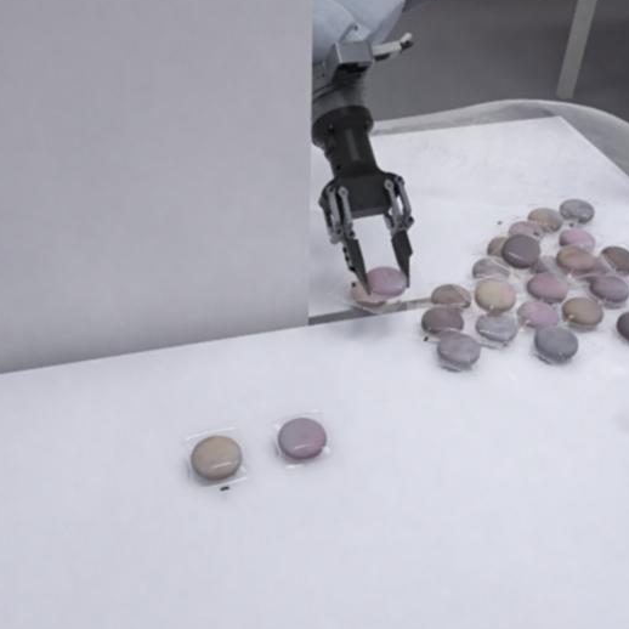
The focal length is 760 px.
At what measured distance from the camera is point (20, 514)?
0.640 m

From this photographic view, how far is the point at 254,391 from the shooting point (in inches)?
29.75

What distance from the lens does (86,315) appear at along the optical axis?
0.756m

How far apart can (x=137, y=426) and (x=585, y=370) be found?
45.8 cm

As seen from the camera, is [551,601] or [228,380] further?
[228,380]

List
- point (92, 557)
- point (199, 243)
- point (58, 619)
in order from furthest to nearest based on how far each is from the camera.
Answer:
point (199, 243) → point (92, 557) → point (58, 619)

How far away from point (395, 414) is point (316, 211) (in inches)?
14.90

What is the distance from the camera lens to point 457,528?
25.00 inches

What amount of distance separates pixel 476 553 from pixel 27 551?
36.5cm

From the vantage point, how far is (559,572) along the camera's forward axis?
0.604 metres

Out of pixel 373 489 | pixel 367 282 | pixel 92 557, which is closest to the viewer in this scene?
pixel 92 557

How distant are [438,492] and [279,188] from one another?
316mm

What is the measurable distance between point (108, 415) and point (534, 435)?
0.408 m

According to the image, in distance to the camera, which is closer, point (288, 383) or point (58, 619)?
point (58, 619)

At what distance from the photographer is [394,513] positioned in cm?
64.6

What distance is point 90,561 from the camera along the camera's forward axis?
60.7 cm

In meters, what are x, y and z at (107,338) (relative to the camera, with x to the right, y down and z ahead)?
(-0.213, 0.024, 0.782)

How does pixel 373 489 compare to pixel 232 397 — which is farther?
pixel 232 397

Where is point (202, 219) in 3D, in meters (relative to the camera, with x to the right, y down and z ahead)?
(-0.106, -0.090, 0.720)

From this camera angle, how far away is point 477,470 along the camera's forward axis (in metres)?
0.683

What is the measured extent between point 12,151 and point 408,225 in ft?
1.296

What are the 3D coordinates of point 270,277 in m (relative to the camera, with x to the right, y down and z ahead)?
(-0.046, -0.038, 0.785)

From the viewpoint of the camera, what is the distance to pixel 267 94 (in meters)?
0.658
